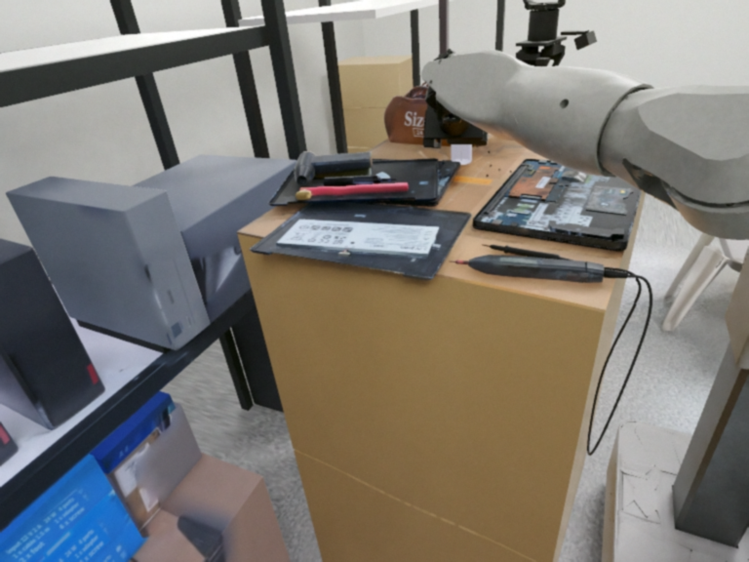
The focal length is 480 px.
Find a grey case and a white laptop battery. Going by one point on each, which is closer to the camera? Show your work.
Grey case: pixel (97, 278), depth ≈ 82.1 cm
White laptop battery: pixel (308, 238), depth ≈ 70.6 cm
Compare the depths: 70.6 < 82.1
Closer: white laptop battery
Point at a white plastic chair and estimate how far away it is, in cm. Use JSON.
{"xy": [705, 257], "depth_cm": 187.3}
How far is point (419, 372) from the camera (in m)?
0.711
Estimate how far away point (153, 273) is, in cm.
75.5
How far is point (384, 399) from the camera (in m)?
0.786
